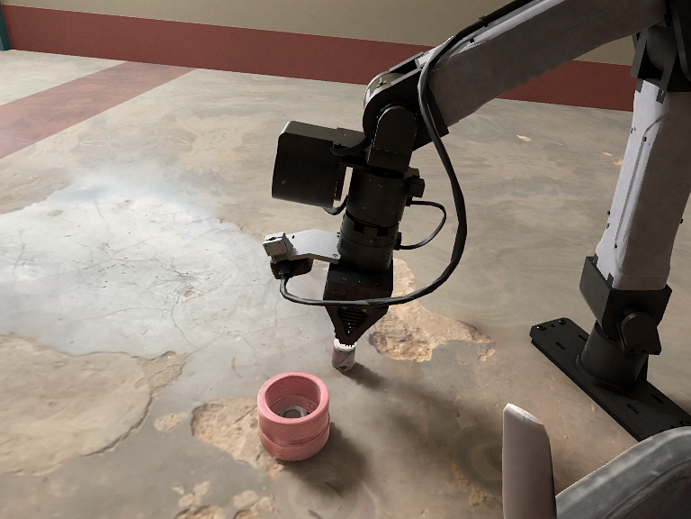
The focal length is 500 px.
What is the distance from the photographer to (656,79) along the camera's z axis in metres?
0.428

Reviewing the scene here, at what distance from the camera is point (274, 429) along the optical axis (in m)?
0.466

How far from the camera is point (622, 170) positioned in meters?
0.474

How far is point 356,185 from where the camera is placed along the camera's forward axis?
460 mm

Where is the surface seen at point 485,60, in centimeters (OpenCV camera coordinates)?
(11.1, -15.8, 39.3)

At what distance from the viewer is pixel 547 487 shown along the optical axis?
0.075 m

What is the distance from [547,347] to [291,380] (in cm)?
33.1

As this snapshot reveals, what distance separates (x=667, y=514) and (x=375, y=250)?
33.4cm

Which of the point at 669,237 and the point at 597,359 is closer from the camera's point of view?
the point at 669,237

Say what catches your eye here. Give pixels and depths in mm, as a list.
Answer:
- pink hollow cylinder (312, 428): 471 mm

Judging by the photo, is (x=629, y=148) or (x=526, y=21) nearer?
(x=526, y=21)

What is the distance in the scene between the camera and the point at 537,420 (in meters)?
0.072

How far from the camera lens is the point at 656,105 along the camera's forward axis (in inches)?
16.15

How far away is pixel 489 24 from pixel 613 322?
0.323 metres

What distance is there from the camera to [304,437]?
0.471m

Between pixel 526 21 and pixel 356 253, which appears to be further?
pixel 356 253

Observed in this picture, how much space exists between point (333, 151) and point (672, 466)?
339 mm

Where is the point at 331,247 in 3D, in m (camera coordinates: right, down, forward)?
(-0.014, -0.012, 0.515)
